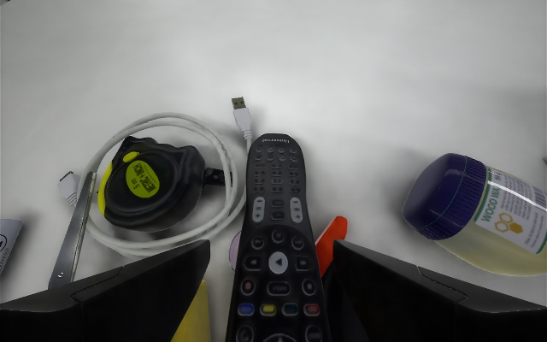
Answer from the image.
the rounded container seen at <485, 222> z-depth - 101 millimeters
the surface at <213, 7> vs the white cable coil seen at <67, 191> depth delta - 170 millimeters
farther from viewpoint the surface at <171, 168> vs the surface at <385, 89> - The surface at <385, 89>
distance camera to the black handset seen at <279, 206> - 112 millimeters
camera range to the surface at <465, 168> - 117 millimeters
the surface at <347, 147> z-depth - 175 millimeters
